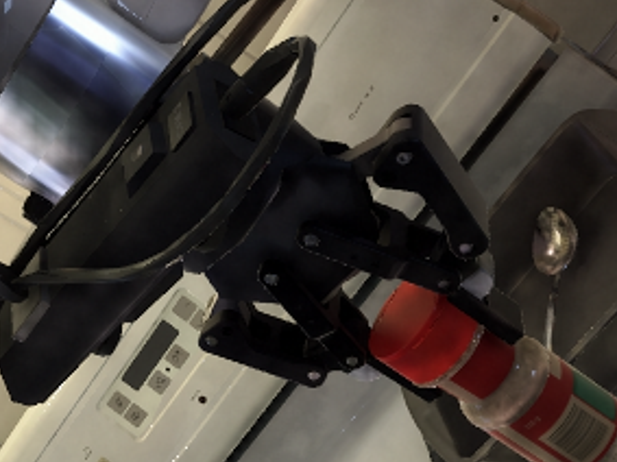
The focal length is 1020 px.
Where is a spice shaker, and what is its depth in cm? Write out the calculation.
Location: (506, 391)
Edges: (475, 425), (533, 338)
Size in pixels = sqrt((533 - 475)^2 + (425 - 338)^2) = 105 px
True size: about 4.5 cm
Distance = focal length * true size / size in pixels = 1020 * 4.5 / 105 = 43.7 cm
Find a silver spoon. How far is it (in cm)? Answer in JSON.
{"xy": [557, 227], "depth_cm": 73.9}
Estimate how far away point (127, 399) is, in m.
0.917
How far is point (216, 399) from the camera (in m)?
0.889
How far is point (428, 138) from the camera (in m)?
0.369
